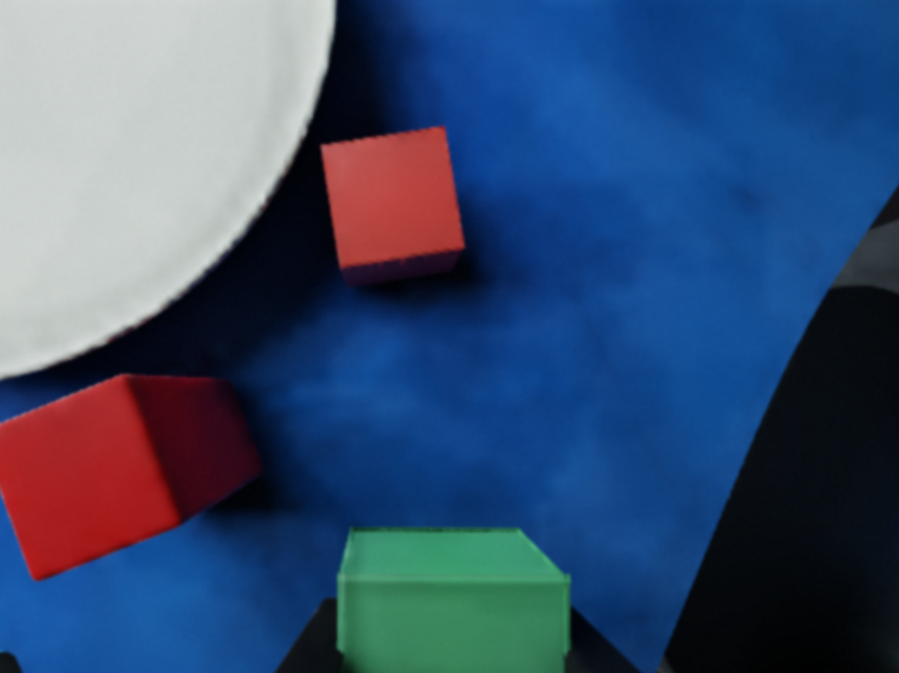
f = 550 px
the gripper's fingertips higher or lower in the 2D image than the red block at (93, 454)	lower
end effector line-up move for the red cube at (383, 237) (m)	left 0.008, up 0.054
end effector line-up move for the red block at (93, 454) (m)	left 0.059, up 0.022
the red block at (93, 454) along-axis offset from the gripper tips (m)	0.016
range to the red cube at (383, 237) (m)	0.131
